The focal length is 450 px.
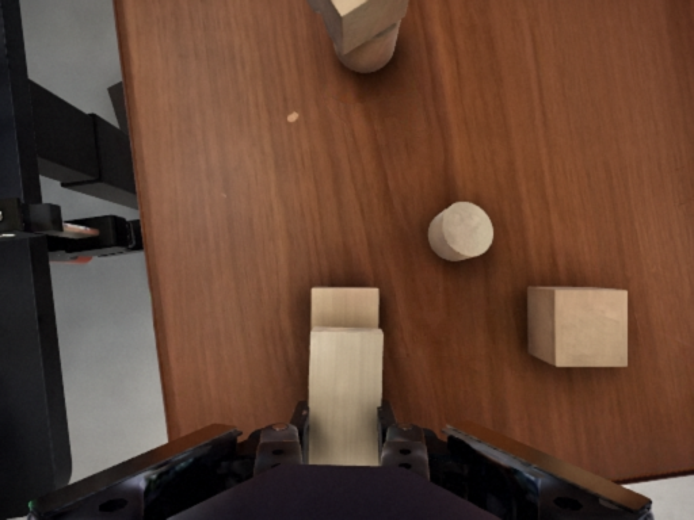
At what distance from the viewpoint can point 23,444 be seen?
256mm

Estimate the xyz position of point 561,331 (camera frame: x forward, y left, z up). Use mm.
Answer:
(180, -85, -28)

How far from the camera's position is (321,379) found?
180mm

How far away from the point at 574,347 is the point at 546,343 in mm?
11

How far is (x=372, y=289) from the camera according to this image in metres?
0.196

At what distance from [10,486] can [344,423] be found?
0.698 ft

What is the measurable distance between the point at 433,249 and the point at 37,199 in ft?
0.770

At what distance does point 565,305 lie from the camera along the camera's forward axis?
0.181 m

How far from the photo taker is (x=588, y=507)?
0.097 meters

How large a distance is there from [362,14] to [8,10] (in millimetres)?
239

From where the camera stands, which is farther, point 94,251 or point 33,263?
point 94,251

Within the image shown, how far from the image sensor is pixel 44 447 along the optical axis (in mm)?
256

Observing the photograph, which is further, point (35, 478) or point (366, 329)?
point (35, 478)

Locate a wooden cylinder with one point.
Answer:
(368, 58)

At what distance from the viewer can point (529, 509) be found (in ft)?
0.394

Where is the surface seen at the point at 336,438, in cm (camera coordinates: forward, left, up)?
(17.9, 0.4, -7.0)

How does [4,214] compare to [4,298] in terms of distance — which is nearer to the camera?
[4,214]

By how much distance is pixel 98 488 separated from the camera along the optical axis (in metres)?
0.104
